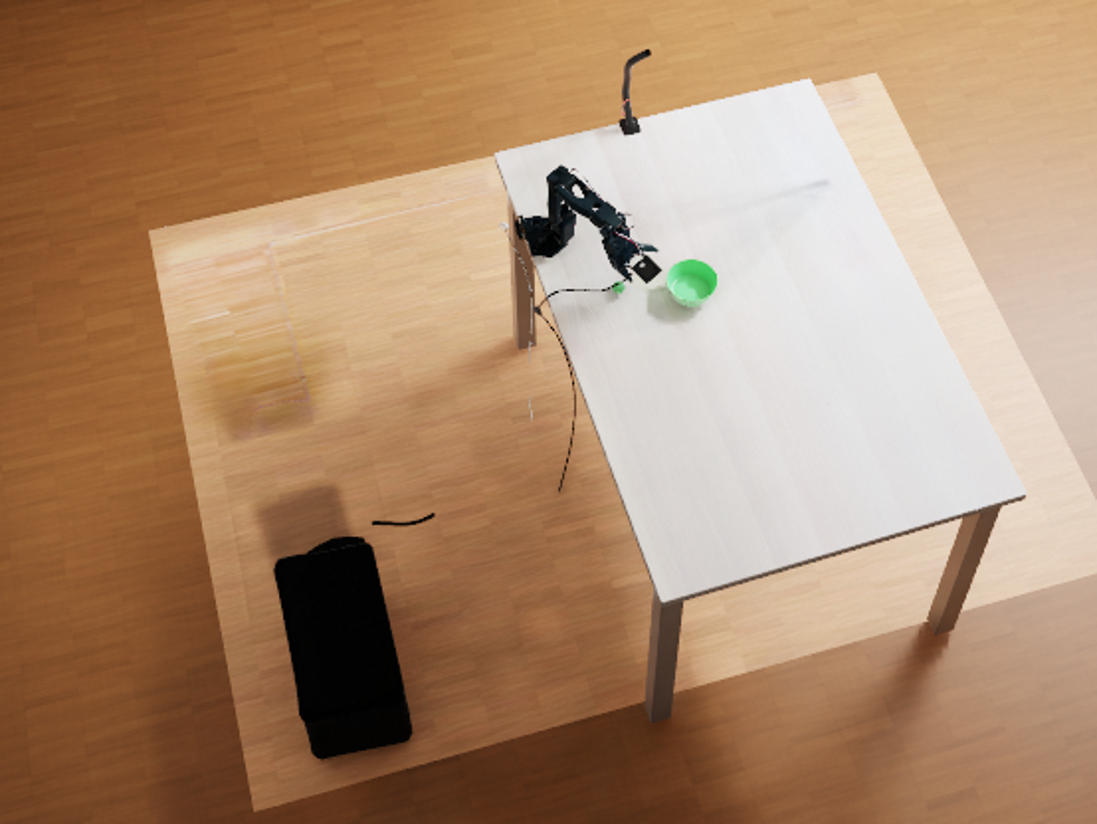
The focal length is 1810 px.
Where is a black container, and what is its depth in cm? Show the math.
Location: (337, 597)
Edges: (291, 656), (391, 635)
Size in pixels = √((391 - 291)² + (656 - 635)²) = 102 px
True size ≈ 22.2 cm
Depth = focal length · true size / size in pixels = 1810 · 22.2 / 102 = 393.9 cm
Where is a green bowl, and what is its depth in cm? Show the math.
Location: (688, 276)
Edges: (673, 263), (708, 298)
Size in pixels = √((708 - 673)² + (298 - 263)²) = 49 px
True size ≈ 11.0 cm
Depth = focal length · true size / size in pixels = 1810 · 11.0 / 49 = 406.3 cm
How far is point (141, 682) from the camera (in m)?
4.211
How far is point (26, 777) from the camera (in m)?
4.068
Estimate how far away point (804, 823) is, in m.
4.053
